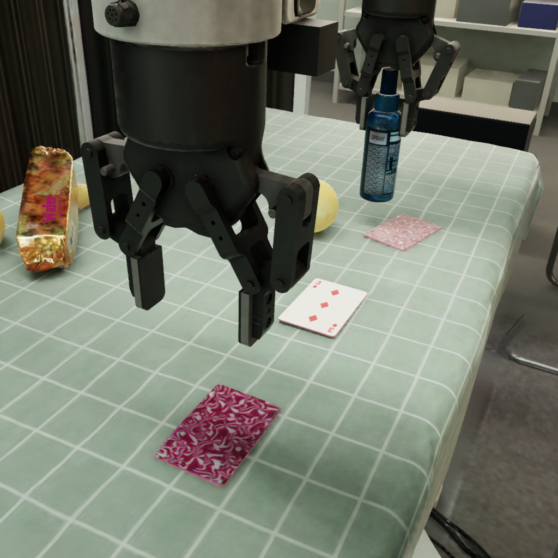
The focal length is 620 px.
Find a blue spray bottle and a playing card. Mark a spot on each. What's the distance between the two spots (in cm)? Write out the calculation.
Blue spray bottle: at (375, 182), depth ≈ 71.6 cm
Playing card: at (329, 314), depth ≈ 58.4 cm
Difference in the image plane ≈ 15.6 cm
Depth difference = 71.6 - 58.4 = 13.2 cm
Straight-line distance = sqrt(difference in the image plane^2 + depth difference^2) = sqrt(15.6^2 + 13.2^2) = 20.4 cm
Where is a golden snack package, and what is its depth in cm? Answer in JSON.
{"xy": [53, 226], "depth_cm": 63.2}
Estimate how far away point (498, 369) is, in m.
1.649
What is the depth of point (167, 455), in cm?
42.7
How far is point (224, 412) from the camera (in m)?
0.465
